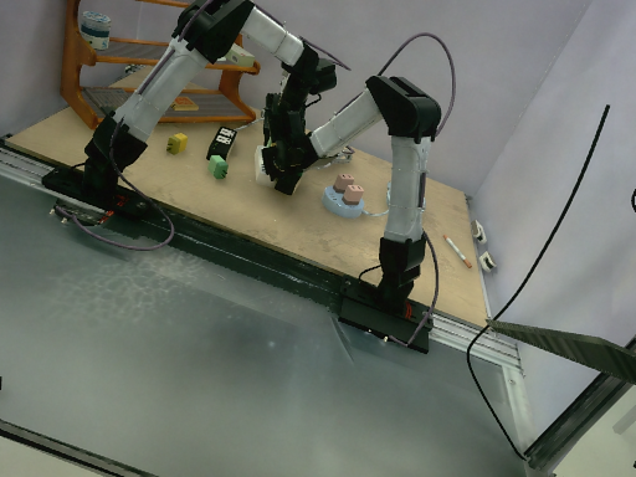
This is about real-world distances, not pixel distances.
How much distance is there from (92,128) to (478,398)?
1027mm

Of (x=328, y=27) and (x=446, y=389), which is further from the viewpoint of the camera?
(x=328, y=27)

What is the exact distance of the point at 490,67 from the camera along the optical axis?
1555 millimetres

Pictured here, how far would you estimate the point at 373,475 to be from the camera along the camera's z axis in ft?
2.433

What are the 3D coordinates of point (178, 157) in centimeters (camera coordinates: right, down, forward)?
(-34.1, -19.8, 128.6)

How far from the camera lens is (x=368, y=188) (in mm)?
1516

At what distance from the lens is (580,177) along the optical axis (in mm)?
628

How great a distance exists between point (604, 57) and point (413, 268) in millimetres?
711

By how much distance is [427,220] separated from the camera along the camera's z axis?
4.855ft

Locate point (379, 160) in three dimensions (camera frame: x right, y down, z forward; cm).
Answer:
(19.9, -25.2, 171.1)

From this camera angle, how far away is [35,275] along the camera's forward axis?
2.702 feet

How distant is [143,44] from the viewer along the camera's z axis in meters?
1.373

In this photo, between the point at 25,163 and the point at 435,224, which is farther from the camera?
the point at 435,224

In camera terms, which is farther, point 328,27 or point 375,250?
point 328,27

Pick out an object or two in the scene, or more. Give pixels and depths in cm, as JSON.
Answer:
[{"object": "green plug", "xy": [218, 165], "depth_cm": 124.3}, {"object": "wooden shelf rack", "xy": [72, 88], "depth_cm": 127.3}, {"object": "black power strip", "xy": [221, 140], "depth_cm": 136.6}, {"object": "light blue round socket", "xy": [328, 200], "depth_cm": 132.4}]

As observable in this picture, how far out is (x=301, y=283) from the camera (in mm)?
1037

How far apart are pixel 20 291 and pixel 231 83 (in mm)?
999

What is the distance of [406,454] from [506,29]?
122.4 centimetres
